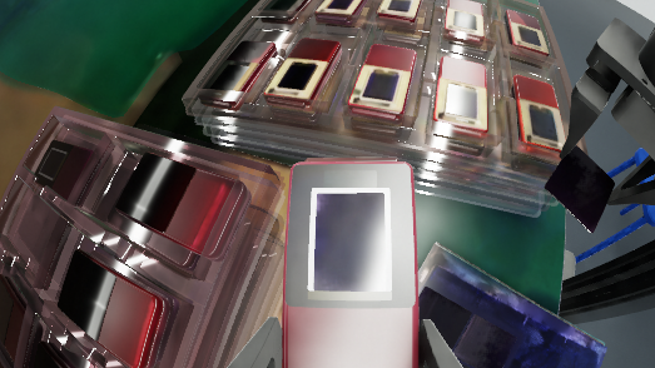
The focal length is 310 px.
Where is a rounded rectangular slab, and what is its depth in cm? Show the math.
Location: (343, 274)
Opposite edges: (283, 284), (417, 284)
Apparent size = 417 − 283 = 134 px
True size ≈ 5.2 cm
Distance from the camera = focal length × true size ÷ apparent size = 310 × 5.2 ÷ 134 = 12.0 cm
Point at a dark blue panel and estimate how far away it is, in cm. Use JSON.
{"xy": [552, 347], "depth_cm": 27.2}
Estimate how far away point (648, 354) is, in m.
0.85
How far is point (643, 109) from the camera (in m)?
0.10
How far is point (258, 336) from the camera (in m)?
0.09
